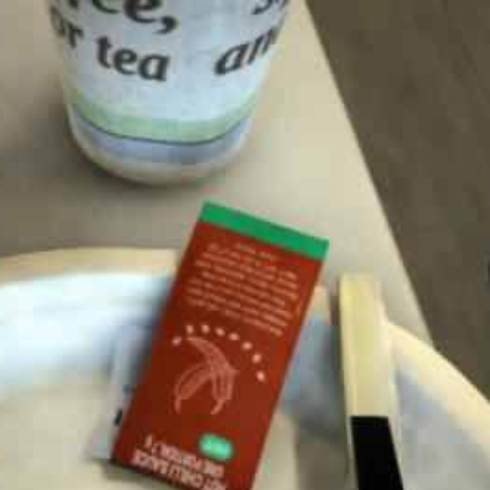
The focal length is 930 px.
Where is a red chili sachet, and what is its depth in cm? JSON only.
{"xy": [226, 413], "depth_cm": 23.8}
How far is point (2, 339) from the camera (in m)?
0.24
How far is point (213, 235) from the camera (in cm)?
25.4
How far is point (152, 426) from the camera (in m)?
0.23
